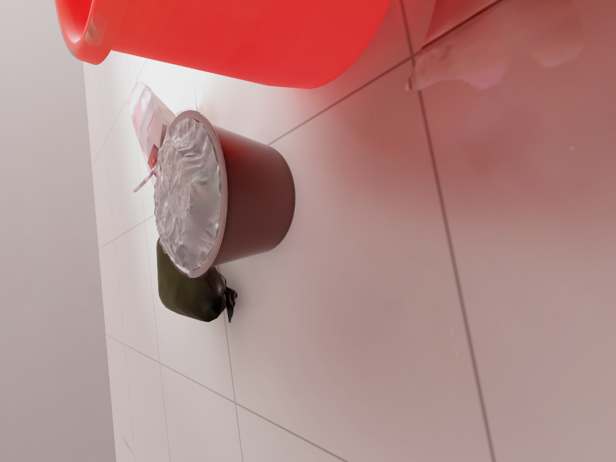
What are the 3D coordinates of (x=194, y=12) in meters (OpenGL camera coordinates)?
(-0.106, 0.203, -0.253)

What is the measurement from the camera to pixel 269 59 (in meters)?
0.344

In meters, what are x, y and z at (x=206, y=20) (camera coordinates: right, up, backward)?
(-0.099, 0.205, -0.264)

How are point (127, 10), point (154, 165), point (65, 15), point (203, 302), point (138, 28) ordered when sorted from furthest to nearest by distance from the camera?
point (203, 302) > point (154, 165) > point (65, 15) > point (138, 28) > point (127, 10)

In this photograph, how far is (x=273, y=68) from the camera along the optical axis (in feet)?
1.206

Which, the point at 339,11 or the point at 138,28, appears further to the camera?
the point at 339,11

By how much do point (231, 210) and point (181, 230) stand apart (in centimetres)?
10.0

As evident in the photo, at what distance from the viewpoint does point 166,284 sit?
66.4 cm

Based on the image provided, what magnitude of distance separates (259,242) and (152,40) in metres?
0.312

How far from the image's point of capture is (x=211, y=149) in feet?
1.323

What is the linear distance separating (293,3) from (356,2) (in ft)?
0.304

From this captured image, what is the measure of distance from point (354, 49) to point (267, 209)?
274 millimetres

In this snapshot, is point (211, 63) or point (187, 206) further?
point (187, 206)

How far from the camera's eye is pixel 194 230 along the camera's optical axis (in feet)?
1.368

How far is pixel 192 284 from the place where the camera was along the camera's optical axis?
64.2 centimetres

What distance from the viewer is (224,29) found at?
0.280m

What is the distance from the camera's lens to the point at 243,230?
0.441m
